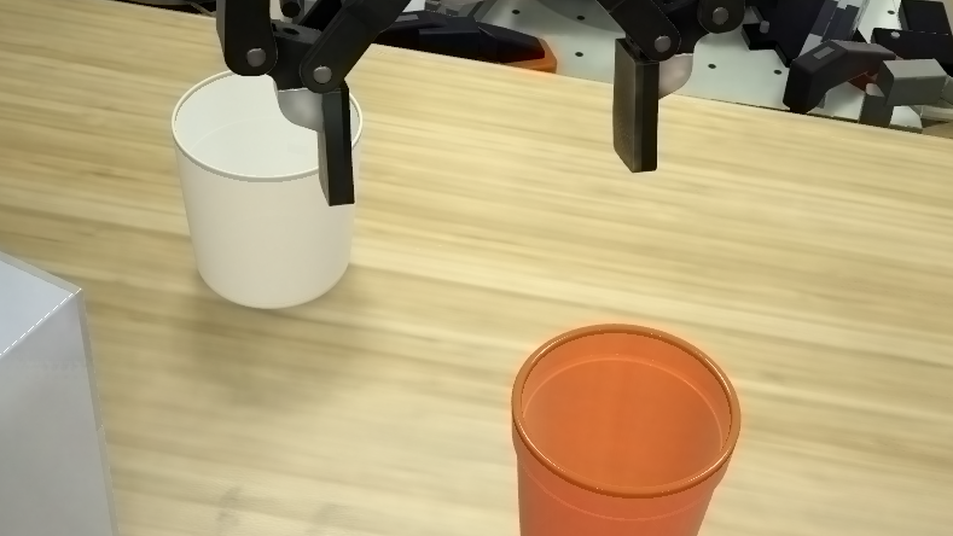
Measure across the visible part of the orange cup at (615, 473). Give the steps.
True size ≈ 6.9 cm
Edge pixels: (518, 478), (727, 469)
Size in the image = √((727 - 518)² + (478 - 469)²) = 209 px
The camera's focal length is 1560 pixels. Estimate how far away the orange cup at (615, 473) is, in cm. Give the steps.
Distance from the camera = focal length × true size / size in the image = 1560 × 6.9 / 209 = 51.5 cm
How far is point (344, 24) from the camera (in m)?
0.428
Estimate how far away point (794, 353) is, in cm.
65.9
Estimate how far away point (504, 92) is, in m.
0.777
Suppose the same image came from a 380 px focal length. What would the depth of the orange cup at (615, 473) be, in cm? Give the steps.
Distance from the camera = focal length × true size / size in the image = 380 × 6.9 / 209 = 12.5 cm
